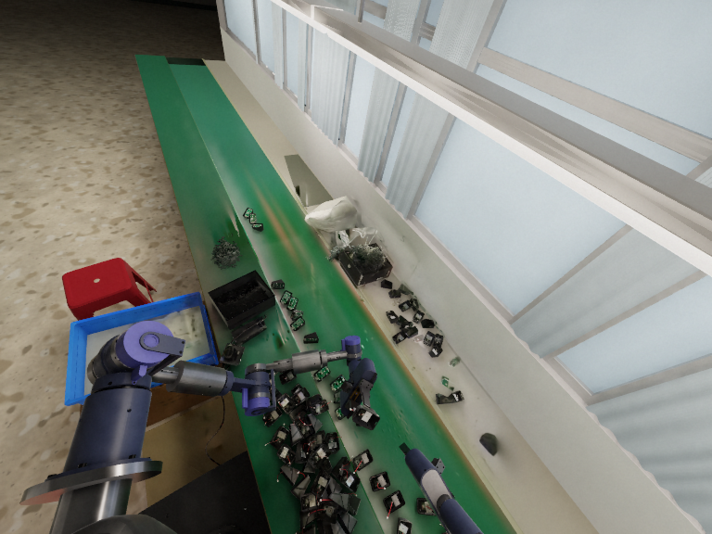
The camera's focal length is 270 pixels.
Query: Tell me which of the housing near column 362, row 415 and the big black box near column 248, row 291 sits nearer to the lens.
(A) the housing
(B) the big black box
Result: (A) the housing
Query: Tell me which of the point at column 34, row 472 and the point at column 708, row 165 sits nearer to the lens.
(A) the point at column 34, row 472
(B) the point at column 708, row 165
Result: (B) the point at column 708, row 165
Query: Tell me which of the point at column 636, row 202 and the point at column 619, row 473 sits nearer to the lens.
(A) the point at column 619, row 473
(B) the point at column 636, row 202
Result: (B) the point at column 636, row 202
Query: Tell me which of the point at column 555, row 509 and the point at column 369, row 375 sits nearer to the lens.
(A) the point at column 555, row 509
(B) the point at column 369, row 375
Result: (B) the point at column 369, row 375
Query: I'd like the distance from the camera to the point at column 362, row 203.
(A) 164.7 cm
(B) 99.6 cm
(C) 60.2 cm
(D) 36.4 cm
Result: (A) 164.7 cm
Query: If you measured straight from the housing near column 362, row 415 to the point at column 708, row 165 with a ruler, what would you get?
(A) 93.9 cm
(B) 44.9 cm
Result: (A) 93.9 cm
Query: how far the point at column 619, row 473 from the big black box near column 248, row 291
(A) 312.0 cm
(B) 149.4 cm
(C) 71.6 cm
(D) 651.3 cm
Result: (B) 149.4 cm
Query: Distance from the point at column 362, row 203 to the point at column 555, row 509?
(A) 160.0 cm
(B) 251.1 cm
Result: (A) 160.0 cm
